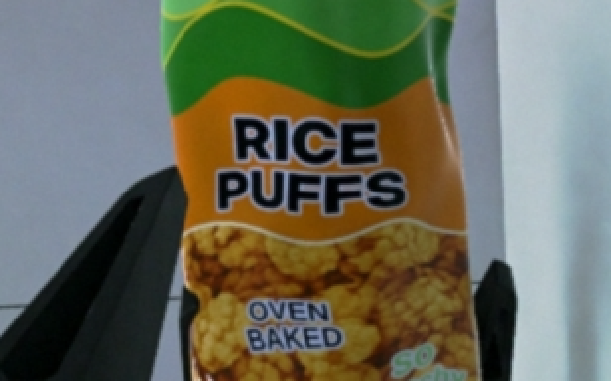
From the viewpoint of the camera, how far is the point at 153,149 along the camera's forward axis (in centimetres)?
87.3

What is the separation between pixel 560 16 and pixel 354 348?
50.1 cm

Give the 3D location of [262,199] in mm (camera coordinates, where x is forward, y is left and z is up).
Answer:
(173, 11, -3)

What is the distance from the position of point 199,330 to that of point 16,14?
81.8 cm

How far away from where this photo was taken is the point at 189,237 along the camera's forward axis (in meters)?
0.187

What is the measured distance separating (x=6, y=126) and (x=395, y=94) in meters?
0.818

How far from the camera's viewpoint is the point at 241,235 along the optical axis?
177 millimetres

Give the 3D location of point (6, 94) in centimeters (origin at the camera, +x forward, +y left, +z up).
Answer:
(88.9, 36.8, 11.6)

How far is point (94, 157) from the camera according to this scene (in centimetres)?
87.7

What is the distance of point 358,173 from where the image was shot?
0.557 ft

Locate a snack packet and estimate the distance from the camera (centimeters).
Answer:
(322,114), 16.6 centimeters

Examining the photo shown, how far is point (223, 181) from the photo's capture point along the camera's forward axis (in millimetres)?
177

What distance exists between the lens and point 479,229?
841mm

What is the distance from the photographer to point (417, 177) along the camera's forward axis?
0.567 ft

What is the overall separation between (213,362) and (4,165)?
0.783 m
